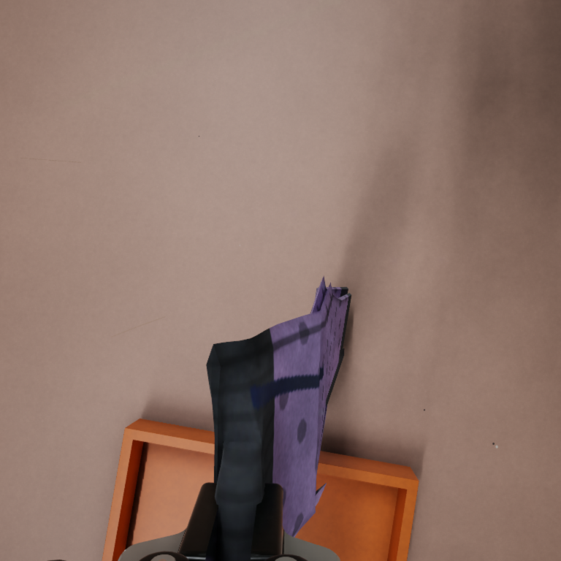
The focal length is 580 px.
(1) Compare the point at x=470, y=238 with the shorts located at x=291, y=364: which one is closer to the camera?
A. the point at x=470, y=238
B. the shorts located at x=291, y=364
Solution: B
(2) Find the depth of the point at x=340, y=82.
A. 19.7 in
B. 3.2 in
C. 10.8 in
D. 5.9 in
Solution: A
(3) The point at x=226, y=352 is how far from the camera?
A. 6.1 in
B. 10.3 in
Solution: A
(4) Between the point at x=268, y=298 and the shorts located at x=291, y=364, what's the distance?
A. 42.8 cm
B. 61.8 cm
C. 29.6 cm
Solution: C
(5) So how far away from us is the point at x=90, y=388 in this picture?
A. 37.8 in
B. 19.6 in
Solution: B
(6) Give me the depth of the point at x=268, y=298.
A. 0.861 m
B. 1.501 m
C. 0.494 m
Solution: C
